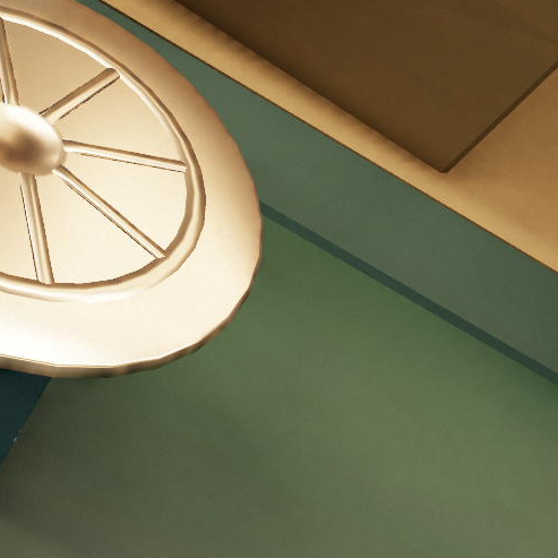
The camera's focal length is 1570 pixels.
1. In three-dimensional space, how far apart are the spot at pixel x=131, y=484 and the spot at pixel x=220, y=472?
Around 2.4 cm.
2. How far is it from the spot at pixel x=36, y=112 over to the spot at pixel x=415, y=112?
It's about 17.4 cm.
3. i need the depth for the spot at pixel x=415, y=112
Approximately 45.8 cm.
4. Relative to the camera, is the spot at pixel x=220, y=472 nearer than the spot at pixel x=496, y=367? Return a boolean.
True
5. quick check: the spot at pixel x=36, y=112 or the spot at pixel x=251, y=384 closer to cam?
Closer: the spot at pixel x=36, y=112
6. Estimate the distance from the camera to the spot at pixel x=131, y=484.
About 33.9 cm from the camera.
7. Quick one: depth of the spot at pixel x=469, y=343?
Around 42.5 cm.
